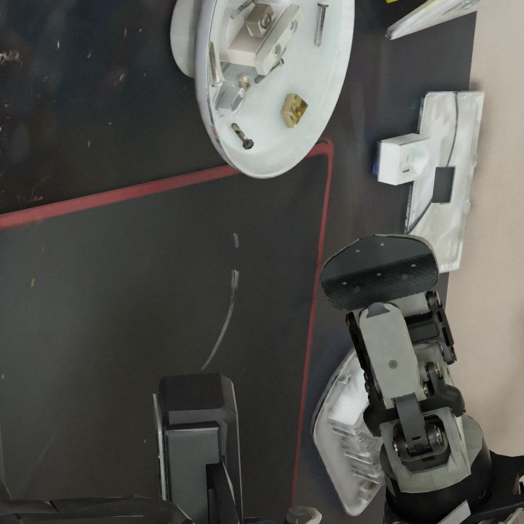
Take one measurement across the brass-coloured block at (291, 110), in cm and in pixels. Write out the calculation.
Real size ≈ 1.5 cm
Endpoints: (285, 122), (300, 97)
Apparent size = √((300 − 285)² + (122 − 97)²) = 29 px
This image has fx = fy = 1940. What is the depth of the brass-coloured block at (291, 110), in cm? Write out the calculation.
Distance from the camera = focal length × real size ÷ apparent size = 1940 × 1.5 ÷ 29 = 100.3 cm
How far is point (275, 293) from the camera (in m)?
1.09
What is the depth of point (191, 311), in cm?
101.2
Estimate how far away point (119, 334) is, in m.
0.96
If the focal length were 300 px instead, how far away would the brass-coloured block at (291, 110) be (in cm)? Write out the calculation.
Distance from the camera = focal length × real size ÷ apparent size = 300 × 1.5 ÷ 29 = 15.5 cm
